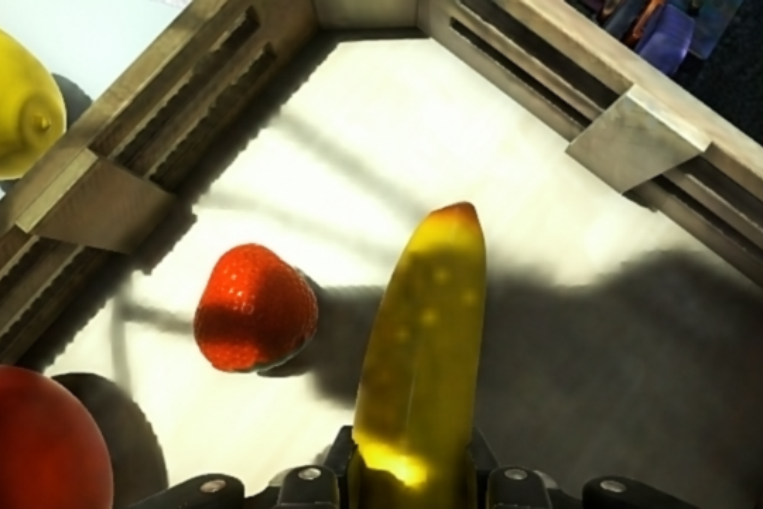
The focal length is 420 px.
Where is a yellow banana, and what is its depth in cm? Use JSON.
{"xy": [399, 455], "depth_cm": 10.8}
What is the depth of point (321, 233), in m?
0.18
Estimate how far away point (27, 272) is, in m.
0.14
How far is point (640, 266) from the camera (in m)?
0.18
